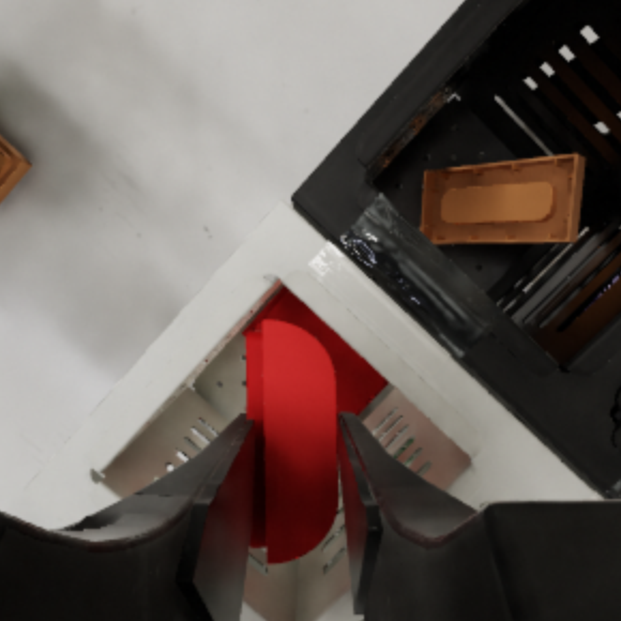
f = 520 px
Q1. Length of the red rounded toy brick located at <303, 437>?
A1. 61 mm.

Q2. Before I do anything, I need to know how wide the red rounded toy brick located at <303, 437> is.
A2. 22 mm.

